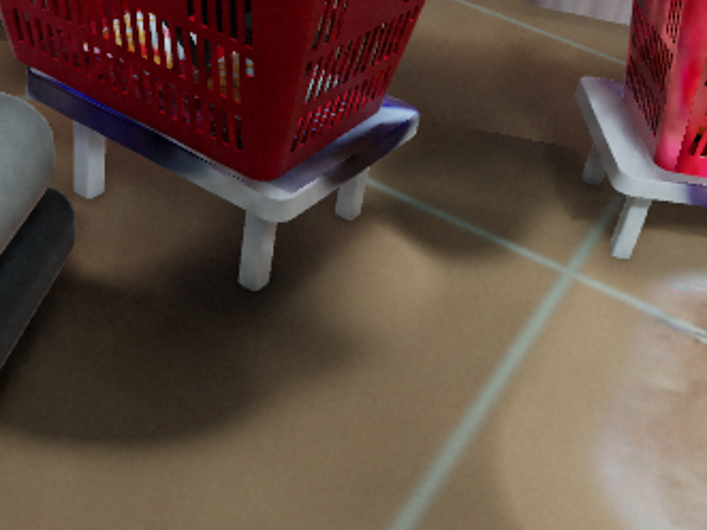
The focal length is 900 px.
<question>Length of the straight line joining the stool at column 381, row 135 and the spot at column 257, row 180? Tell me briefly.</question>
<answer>14.3 cm or so.</answer>
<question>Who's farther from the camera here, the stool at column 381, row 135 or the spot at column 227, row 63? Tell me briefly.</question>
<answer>The stool at column 381, row 135 is farther.</answer>
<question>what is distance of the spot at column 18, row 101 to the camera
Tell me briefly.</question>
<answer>Close to 64.9 cm.</answer>
